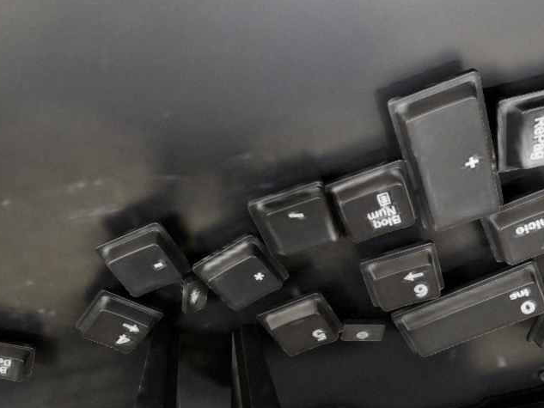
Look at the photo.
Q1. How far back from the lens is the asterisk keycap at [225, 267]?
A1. 146 millimetres.

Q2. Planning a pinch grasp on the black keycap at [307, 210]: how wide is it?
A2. 17 millimetres.

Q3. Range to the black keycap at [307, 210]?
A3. 135 millimetres.

